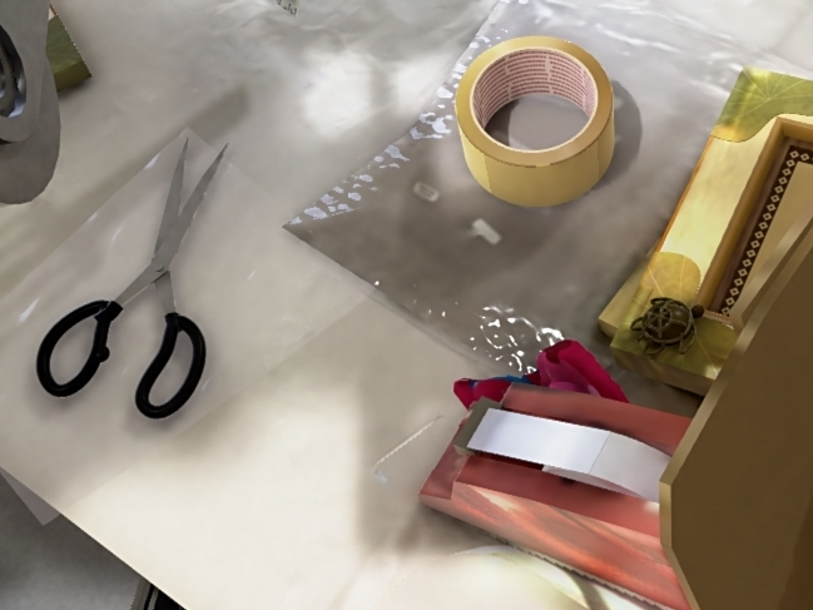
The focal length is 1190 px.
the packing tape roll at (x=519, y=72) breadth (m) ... 0.095
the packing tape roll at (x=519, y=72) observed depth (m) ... 0.761
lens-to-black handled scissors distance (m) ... 0.762
